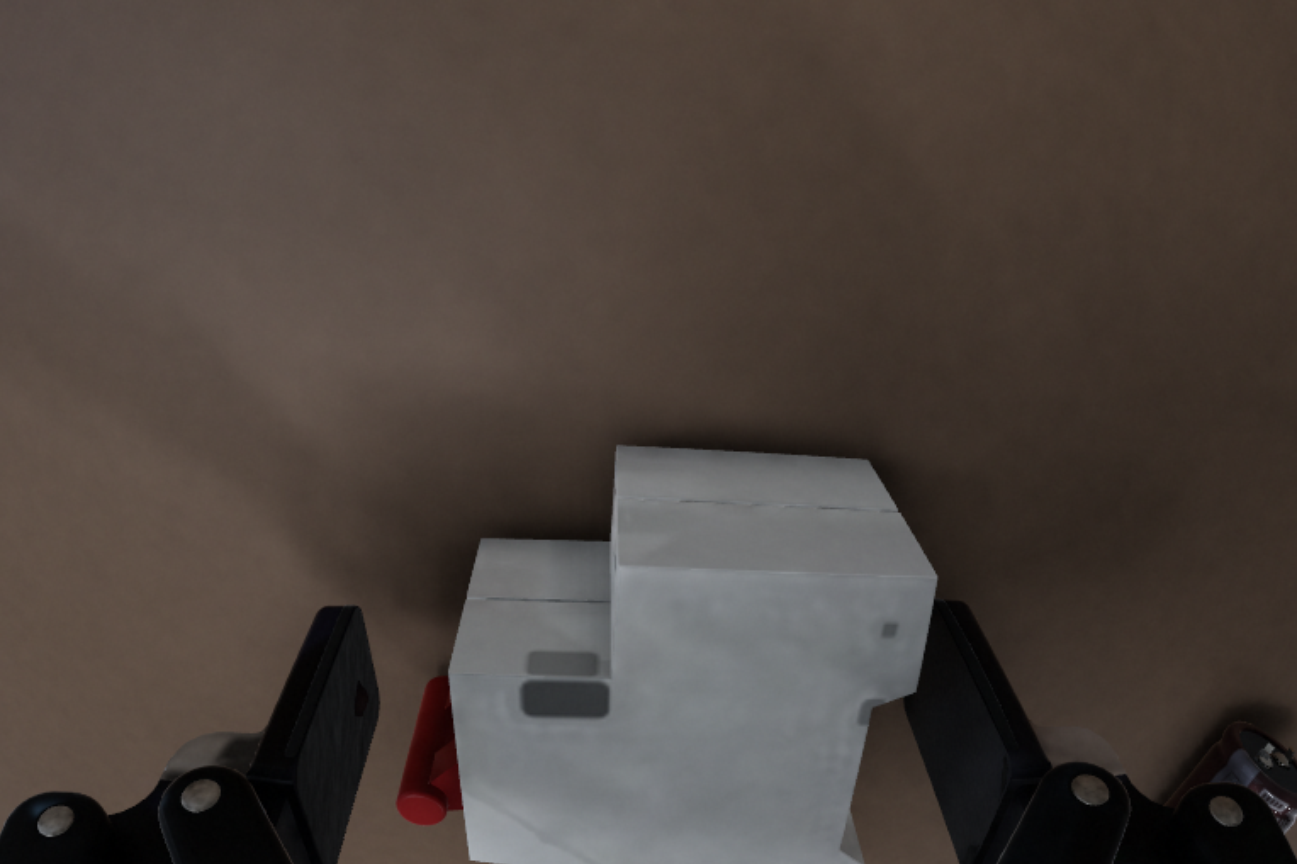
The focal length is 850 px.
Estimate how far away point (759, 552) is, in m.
0.107
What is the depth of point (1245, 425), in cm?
13.1
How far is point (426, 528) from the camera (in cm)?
14.2
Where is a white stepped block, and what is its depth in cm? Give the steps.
Location: (591, 751)
Edges: (463, 611), (867, 730)
Apparent size = √((867 - 463)² + (730 - 611)²) = 421 px
Actual size ≈ 6.1 cm
Distance = focal length · actual size / apparent size = 850 · 6.1 / 421 = 12.3 cm
